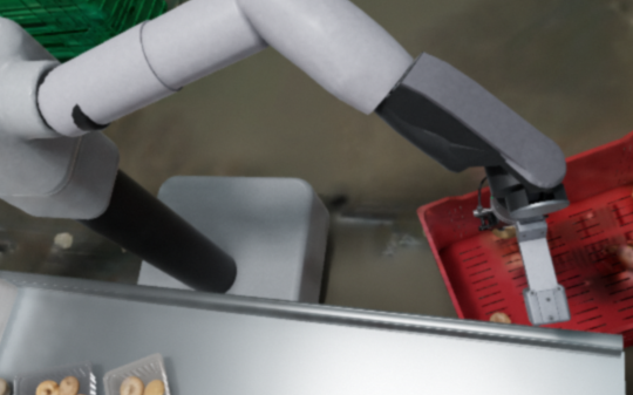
Query: Need the farther of the point at (x=626, y=154) and the point at (x=223, y=27) from the camera.
Result: the point at (x=626, y=154)
Query: What's the z-distance of the point at (x=238, y=319) from the camera?
Result: ~1.103 m
Query: What distance is the point at (x=368, y=362) from the camera at?
Result: ~1.021 m
Query: Looking at this photo, what's the depth of the point at (x=593, y=161)?
Result: ~1.582 m
Query: Depth reading at the point at (x=54, y=358)?
Result: ~1.167 m
